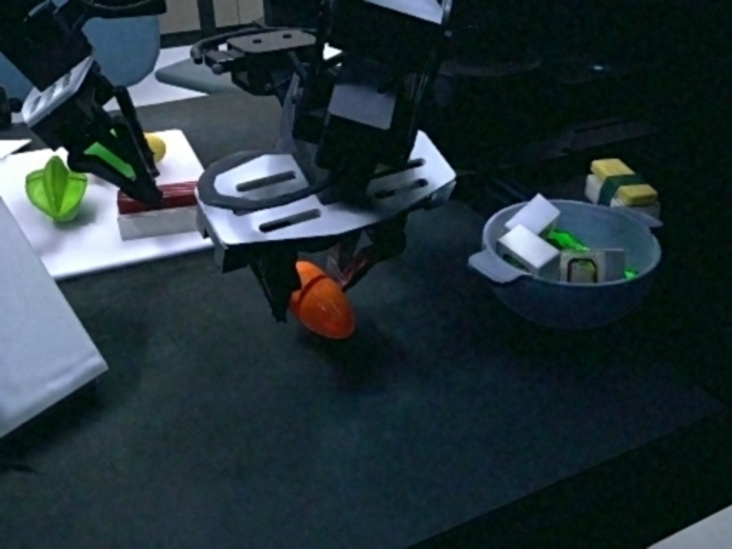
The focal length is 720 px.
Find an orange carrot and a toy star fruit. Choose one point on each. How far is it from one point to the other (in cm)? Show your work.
Orange carrot: at (336, 322), depth ≈ 44.5 cm
Toy star fruit: at (40, 192), depth ≈ 61.9 cm
Gap in the image plane ≈ 28.0 cm
Depth gap = 61.9 - 44.5 = 17.4 cm
Distance = √(gap in the image plane² + depth gap²) = √(28.0² + 17.4²) = 33.0 cm
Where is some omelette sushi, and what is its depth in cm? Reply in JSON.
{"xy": [592, 190], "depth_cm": 66.4}
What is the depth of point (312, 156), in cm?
38.2
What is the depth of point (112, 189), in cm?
68.9
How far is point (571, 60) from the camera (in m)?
0.80
